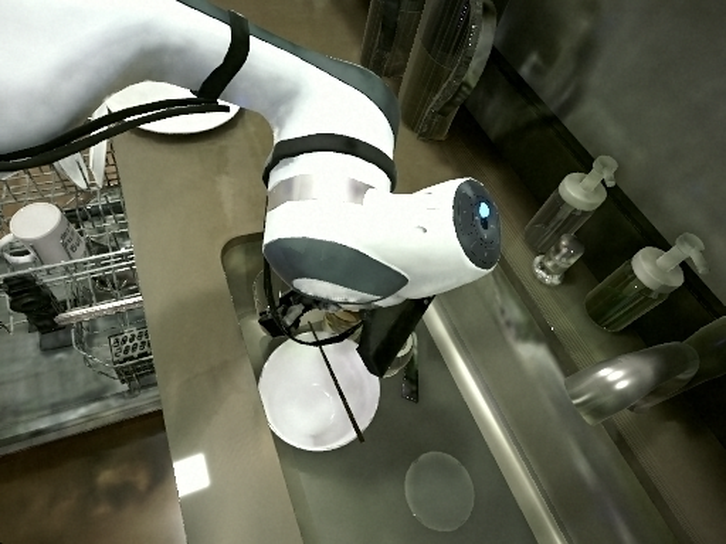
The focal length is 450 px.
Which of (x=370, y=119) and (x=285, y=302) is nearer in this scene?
(x=370, y=119)

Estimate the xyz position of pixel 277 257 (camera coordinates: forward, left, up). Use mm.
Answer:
(316, 60, 10)

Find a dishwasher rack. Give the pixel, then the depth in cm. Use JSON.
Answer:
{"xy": [50, 310], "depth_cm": 73.4}

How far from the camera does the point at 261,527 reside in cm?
41.3

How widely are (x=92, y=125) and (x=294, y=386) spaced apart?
0.537m

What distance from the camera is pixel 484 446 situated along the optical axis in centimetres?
72.7

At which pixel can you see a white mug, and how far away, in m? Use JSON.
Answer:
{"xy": [33, 227], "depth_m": 0.785}

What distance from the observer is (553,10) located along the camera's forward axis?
67.8cm

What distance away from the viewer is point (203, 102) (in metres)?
0.300

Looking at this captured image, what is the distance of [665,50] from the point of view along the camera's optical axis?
1.802ft

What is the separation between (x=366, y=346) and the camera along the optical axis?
46.4 cm

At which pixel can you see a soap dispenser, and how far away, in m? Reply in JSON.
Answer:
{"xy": [548, 221], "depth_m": 0.642}

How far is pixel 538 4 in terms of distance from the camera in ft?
2.298

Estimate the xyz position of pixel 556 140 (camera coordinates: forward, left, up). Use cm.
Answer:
(70.1, -30.0, 20.3)

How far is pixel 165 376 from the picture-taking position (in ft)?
1.541

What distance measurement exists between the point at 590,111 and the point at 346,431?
58.5cm

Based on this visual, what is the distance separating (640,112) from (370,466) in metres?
0.617

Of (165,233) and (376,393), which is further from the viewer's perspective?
(376,393)

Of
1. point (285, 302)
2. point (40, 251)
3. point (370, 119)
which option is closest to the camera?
point (370, 119)

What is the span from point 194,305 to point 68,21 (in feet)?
1.167
